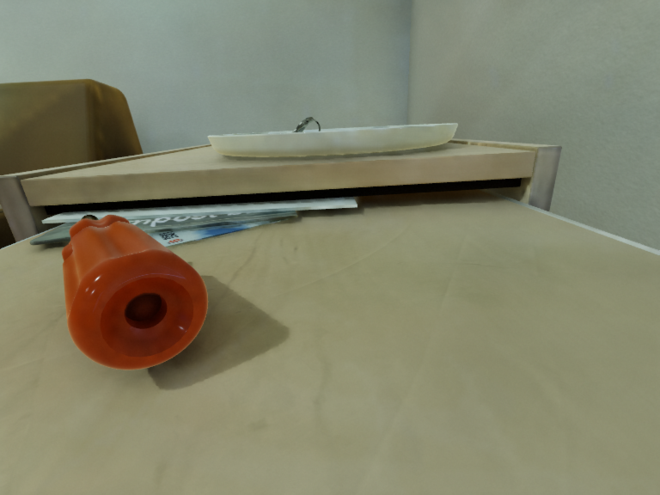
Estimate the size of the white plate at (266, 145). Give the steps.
Real span ≈ 21.7 cm
Edge pixels: (213, 148), (453, 136)
Span in the image = √((453 - 213)² + (148 - 136)²) = 240 px
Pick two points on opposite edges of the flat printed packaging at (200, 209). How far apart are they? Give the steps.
Real span ≈ 21.5 cm
Edge pixels: (46, 218), (356, 201)
Span in the image = √((356 - 46)² + (218 - 201)²) = 310 px
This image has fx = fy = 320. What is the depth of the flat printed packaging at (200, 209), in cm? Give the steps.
Distance from the camera = focal length · real span / span in the image = 320 · 21.5 / 310 = 22.2 cm
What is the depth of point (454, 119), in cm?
61.1
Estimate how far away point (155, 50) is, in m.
0.815
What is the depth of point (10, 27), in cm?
78.1
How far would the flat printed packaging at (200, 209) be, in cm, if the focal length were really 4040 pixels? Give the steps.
Distance from the camera = focal length · real span / span in the image = 4040 · 21.5 / 310 = 280.2 cm
